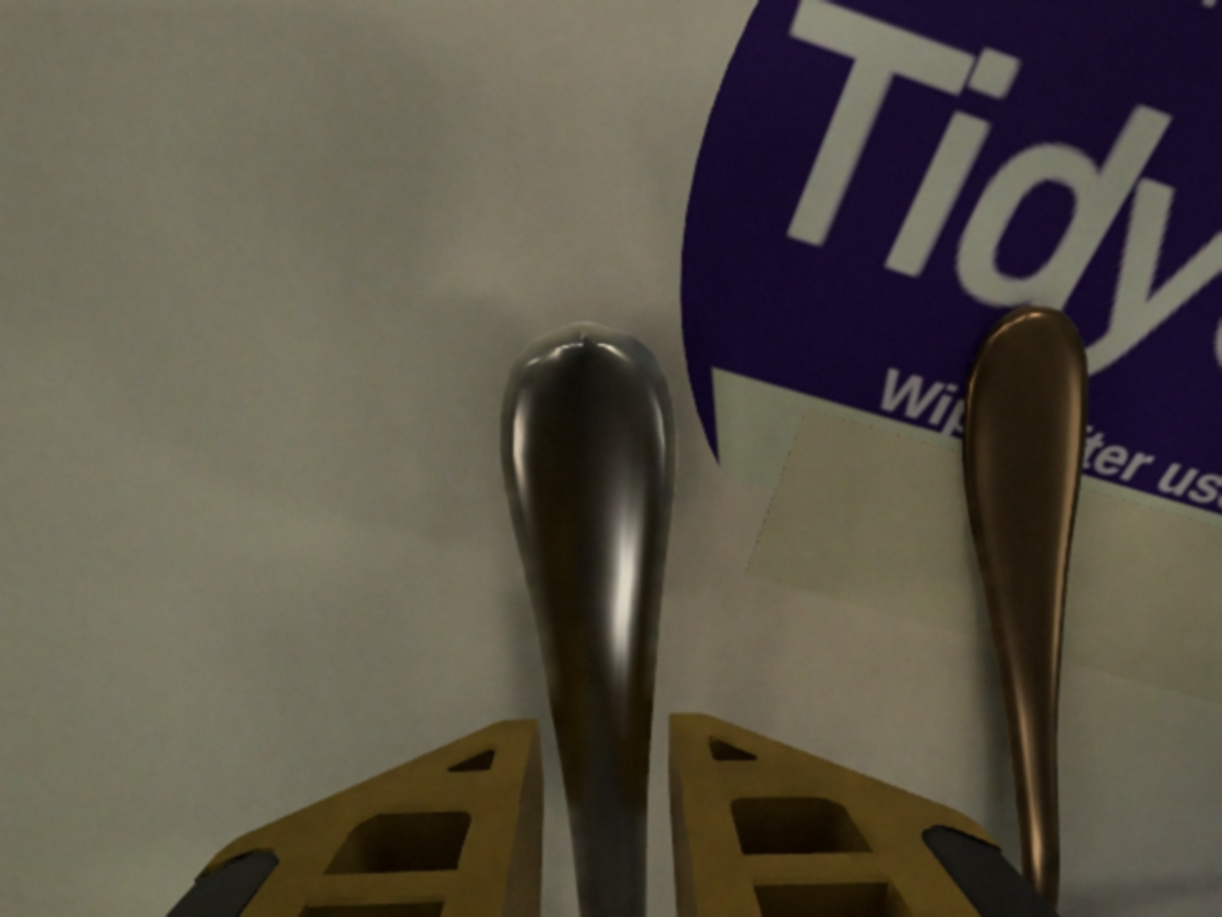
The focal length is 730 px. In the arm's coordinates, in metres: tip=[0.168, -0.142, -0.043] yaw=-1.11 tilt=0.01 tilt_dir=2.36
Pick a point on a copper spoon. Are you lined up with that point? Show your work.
Copper spoon: pixel (1016, 430)
Where the gripper would land: (605, 608)
Offset right in the image ≈ 0.057 m
Offset up in the image ≈ 0.032 m
Image right, in the arm's axes = (cos(yaw), sin(yaw)) = (cos(-1.11), sin(-1.11)) = (0.445, -0.896)
Image up, in the arm's axes = (-sin(yaw), cos(yaw)) = (0.896, 0.445)
Move = offset right × image right + offset up × image up = 0.057 × (0.445, -0.896) + 0.032 × (0.896, 0.445) = (0.054, -0.037) m
New position = tip + move = (0.168, -0.142) + (0.054, -0.037) = (0.222, -0.179) m
Distance to move = √(0.054² + (-0.037)²) = 0.065 m
Lined up (within 0.02 m)? 0.065 ≥ 0.02, so no
